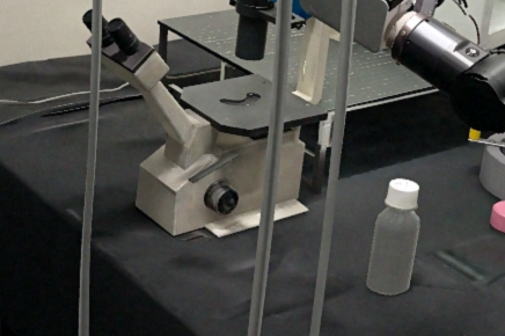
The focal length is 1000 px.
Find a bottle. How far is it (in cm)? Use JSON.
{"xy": [380, 279], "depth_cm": 137.3}
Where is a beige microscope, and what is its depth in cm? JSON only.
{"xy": [228, 188], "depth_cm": 148.8}
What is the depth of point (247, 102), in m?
1.564
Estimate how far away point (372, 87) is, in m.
1.713
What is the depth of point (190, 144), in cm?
147.3
